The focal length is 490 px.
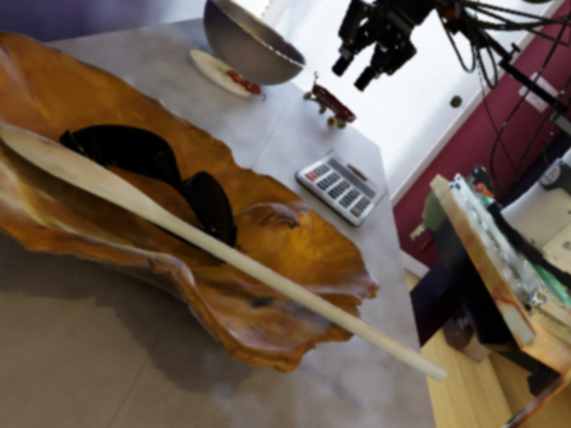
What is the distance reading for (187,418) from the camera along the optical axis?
0.842ft

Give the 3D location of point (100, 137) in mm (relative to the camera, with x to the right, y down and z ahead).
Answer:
(-123, -51, 368)

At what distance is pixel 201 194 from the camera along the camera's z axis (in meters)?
0.38

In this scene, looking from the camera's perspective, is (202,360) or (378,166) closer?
(202,360)

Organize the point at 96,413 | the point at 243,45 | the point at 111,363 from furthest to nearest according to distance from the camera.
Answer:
the point at 243,45 → the point at 111,363 → the point at 96,413

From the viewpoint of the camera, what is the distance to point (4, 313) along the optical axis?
0.833 ft

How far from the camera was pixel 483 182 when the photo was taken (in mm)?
1106

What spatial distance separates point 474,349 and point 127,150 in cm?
230.3

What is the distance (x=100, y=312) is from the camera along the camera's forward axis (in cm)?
28.5

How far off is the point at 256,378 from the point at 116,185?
142 mm

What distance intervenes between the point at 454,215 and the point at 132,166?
29.52 inches

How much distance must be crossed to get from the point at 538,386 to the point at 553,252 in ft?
0.87

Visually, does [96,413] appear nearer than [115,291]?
Yes

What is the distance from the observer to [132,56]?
2.066ft

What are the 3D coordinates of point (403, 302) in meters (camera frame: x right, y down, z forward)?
(0.130, 0.097, 0.514)

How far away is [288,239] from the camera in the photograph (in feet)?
1.29

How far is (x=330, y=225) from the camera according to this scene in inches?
17.20
